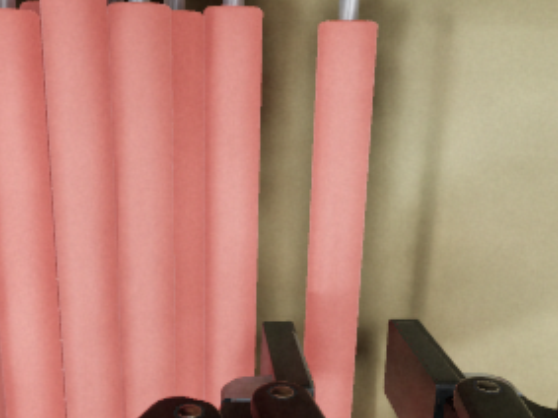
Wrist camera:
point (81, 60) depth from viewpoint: 13.8 cm
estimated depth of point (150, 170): 14.8 cm
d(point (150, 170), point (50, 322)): 4.5 cm
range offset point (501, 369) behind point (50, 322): 4.4 cm
